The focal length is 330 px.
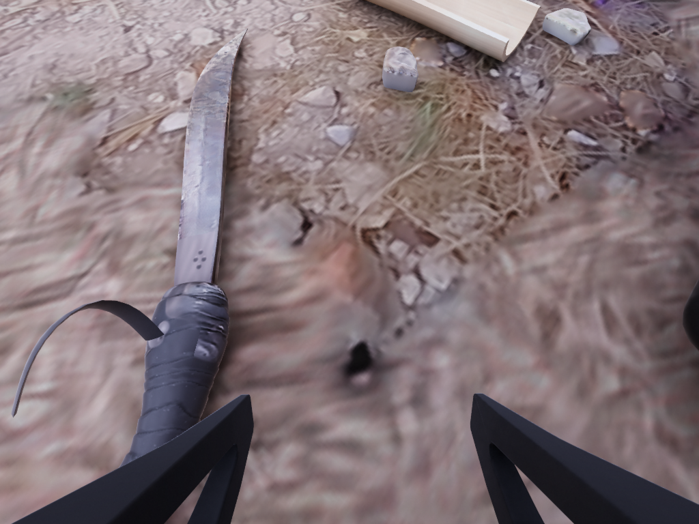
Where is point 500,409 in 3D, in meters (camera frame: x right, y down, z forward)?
(0.042, 0.041, 0.092)

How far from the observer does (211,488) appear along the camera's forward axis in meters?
0.089

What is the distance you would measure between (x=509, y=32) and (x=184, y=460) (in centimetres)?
43.4

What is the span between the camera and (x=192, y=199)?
244mm

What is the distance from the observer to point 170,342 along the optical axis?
0.174 m

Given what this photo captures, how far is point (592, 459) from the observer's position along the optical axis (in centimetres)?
6.5

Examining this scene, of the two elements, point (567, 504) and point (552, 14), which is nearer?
point (567, 504)

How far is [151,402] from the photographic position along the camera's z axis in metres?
0.167

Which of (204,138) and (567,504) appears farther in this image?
(204,138)

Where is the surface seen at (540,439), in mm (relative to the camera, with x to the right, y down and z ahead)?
(43, 40, 74)

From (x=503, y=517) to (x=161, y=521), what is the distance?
0.272ft

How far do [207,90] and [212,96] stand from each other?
14mm

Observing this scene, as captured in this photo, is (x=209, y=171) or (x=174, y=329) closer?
(x=174, y=329)

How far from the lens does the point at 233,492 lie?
93mm

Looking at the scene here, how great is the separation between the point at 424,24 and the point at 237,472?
1.356 ft

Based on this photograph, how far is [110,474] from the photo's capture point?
2.42 inches

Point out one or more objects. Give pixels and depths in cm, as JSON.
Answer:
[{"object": "machete", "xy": [179, 391], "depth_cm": 17.0}, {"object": "small grey stone", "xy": [401, 67], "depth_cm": 29.2}, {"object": "white stone", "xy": [575, 26], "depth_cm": 32.8}]

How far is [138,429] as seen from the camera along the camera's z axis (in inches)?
6.52
